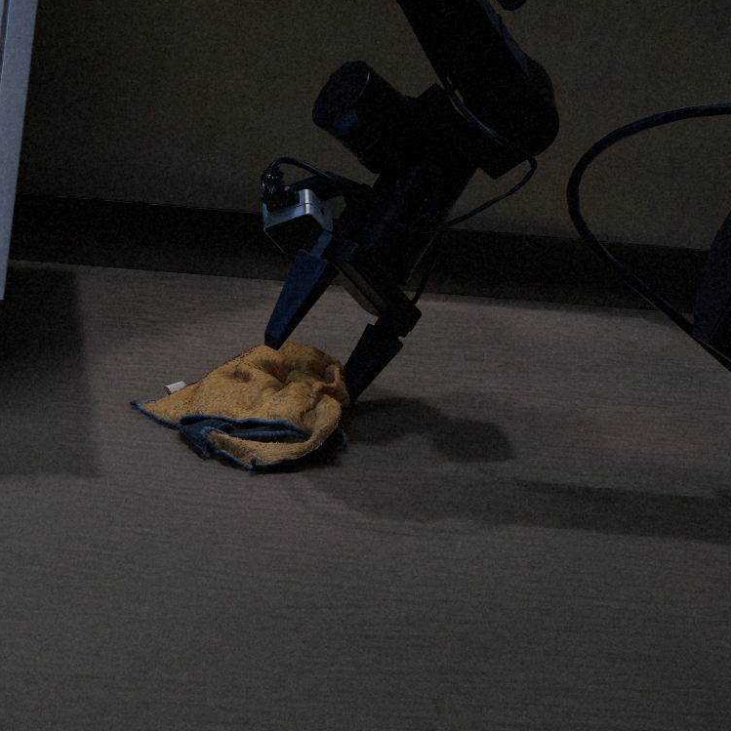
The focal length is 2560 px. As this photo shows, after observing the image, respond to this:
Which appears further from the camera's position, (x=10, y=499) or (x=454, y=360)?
(x=454, y=360)

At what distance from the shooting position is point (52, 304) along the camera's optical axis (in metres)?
2.027

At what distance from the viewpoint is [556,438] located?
6.227 feet

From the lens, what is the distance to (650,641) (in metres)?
1.585

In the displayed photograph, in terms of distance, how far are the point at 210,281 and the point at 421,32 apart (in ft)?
1.433

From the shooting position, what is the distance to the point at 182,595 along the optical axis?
1555 millimetres

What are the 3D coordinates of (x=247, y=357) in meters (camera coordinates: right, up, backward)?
(-0.085, 0.006, -1.836)

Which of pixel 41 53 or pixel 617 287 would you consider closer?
pixel 41 53

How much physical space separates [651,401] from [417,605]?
47.3cm

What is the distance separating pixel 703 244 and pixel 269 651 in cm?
83.9

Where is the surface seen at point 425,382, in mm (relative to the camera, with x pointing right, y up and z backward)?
(46, -13, -1976)

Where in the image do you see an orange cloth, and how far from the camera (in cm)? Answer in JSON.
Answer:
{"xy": [263, 407], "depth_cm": 178.7}

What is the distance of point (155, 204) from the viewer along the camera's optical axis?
2.123 meters

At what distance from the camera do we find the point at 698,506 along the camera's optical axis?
1809 mm

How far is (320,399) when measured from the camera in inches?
70.47

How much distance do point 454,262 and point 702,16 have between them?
0.291 meters

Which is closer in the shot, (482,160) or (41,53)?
(482,160)

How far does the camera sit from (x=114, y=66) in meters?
2.078
